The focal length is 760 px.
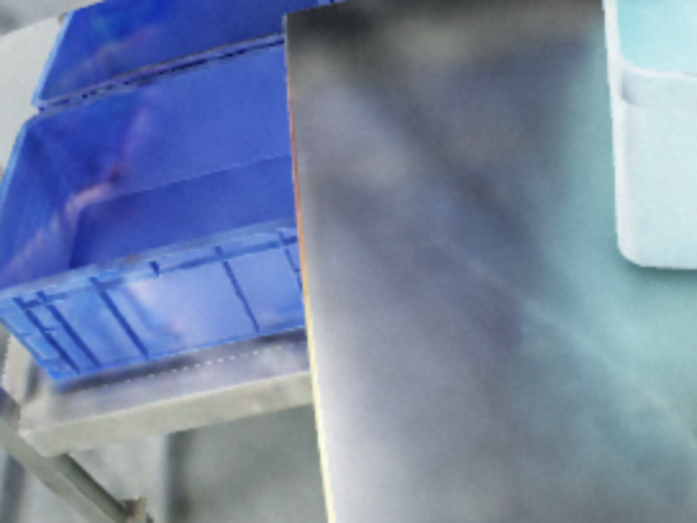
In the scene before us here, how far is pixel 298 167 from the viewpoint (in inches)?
14.97

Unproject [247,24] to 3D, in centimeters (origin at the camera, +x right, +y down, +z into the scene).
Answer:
(-17.7, -40.4, 125.3)

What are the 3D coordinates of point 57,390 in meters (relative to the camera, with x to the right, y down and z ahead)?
(-0.344, 0.145, 0.843)

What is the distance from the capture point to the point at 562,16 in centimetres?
43.3

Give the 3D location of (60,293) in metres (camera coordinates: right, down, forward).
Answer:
(-0.298, 0.028, 0.749)

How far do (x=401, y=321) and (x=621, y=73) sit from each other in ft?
0.44

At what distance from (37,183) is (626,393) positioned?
85.2 cm

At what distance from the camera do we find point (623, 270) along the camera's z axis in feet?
0.98

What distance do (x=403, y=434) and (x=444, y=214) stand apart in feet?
0.36

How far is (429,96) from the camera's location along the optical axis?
400 mm

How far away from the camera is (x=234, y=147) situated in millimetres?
1014

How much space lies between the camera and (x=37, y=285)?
2.380 feet

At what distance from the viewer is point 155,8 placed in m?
1.21

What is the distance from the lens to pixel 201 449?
4.009 ft

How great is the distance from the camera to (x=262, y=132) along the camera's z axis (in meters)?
1.00
